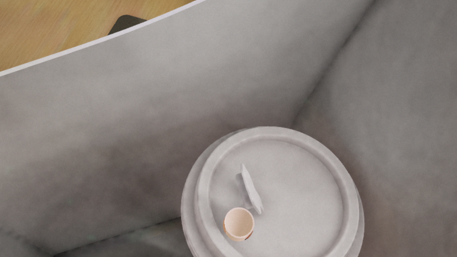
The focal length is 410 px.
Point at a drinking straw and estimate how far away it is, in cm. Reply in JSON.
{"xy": [243, 224], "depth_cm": 21.1}
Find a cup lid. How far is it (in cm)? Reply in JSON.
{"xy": [306, 238], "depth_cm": 19.0}
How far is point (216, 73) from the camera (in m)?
0.192
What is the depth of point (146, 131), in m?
0.235
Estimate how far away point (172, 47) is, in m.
0.149
